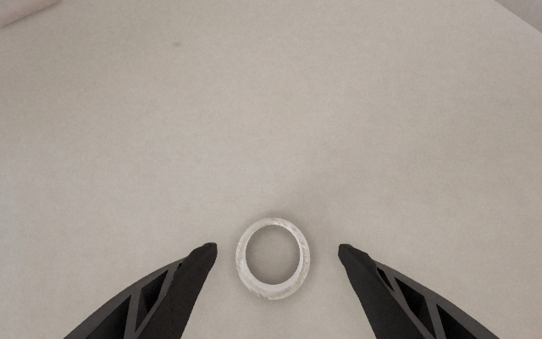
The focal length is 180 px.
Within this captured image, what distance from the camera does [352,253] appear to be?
8.7cm

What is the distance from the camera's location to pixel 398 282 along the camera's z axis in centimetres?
6.8

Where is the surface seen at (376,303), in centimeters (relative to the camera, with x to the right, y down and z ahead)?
(4.1, 5.2, 6.8)

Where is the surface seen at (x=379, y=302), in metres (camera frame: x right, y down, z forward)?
(0.041, 0.050, 0.066)

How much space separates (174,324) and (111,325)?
1.9cm

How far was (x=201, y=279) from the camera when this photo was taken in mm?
83

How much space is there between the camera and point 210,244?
0.308ft

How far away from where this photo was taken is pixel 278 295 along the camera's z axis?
10.1cm

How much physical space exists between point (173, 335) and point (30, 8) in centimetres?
34.5

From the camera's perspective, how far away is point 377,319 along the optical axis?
2.65 inches

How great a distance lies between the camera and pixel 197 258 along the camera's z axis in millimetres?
81

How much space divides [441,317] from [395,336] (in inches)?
0.60

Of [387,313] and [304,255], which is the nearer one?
[387,313]

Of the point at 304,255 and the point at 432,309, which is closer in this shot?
the point at 432,309

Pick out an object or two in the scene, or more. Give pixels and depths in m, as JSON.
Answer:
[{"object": "clear tape roll", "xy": [301, 274], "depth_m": 0.105}]

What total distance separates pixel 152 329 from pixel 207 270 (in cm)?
3.7

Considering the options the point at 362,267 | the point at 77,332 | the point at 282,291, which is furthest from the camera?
the point at 282,291

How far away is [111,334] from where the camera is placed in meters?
0.05
